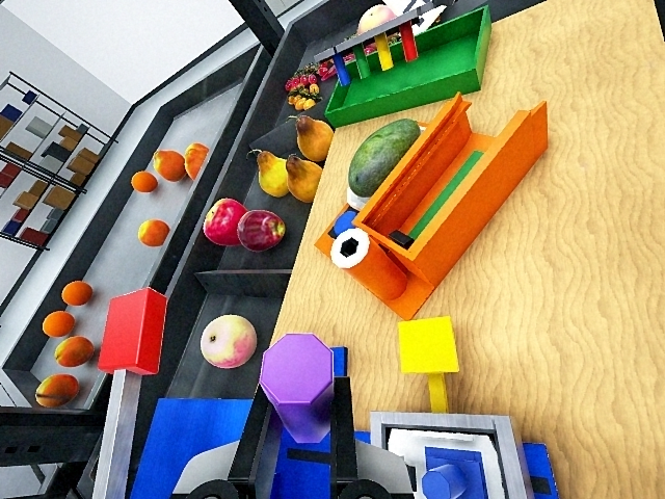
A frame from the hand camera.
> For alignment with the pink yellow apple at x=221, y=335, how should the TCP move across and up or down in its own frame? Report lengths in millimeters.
left 151 / down 160
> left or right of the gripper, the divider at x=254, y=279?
left
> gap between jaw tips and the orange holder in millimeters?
258
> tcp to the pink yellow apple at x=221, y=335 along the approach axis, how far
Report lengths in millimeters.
295
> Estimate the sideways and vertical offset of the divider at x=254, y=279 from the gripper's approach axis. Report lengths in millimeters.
left 122 / down 107
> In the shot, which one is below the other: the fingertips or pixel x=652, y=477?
Pixel x=652, y=477
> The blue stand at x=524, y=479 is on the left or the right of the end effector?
right
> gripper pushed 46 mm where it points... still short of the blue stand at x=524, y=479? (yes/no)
No
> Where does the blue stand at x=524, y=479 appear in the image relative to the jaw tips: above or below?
Below
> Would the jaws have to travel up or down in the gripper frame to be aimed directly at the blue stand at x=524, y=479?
down
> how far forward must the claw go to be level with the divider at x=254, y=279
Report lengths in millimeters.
381
